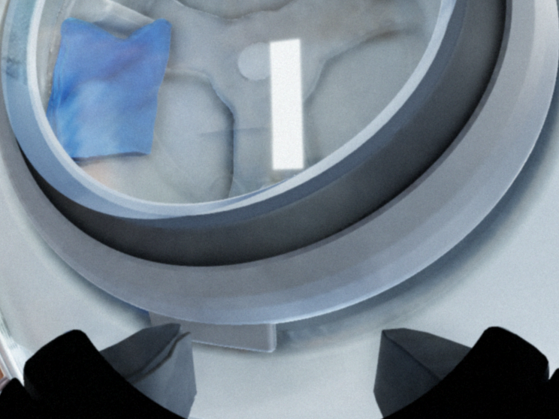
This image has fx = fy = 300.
Find the distance between pixel (x=380, y=221) and the camera. Use cm. Answer: Roughly 7.0 centimeters.
Need depth of pixel (x=117, y=291) from the camera. Use cm. Answer: I'd estimate 9.5 centimeters.
which of pixel (x=319, y=326) and pixel (x=359, y=212) does the camera see from farther away Answer: Probably pixel (x=319, y=326).
From the camera's viewpoint, is pixel (x=338, y=161) closer in than pixel (x=76, y=305)? Answer: Yes
How far away from the viewer does pixel (x=330, y=375) sit (cm)? Answer: Estimated at 9.4 centimeters.
Could you tell me how far apart pixel (x=76, y=305) and pixel (x=117, y=291) really are (cm)? Answer: It comes to 4.3 centimeters.
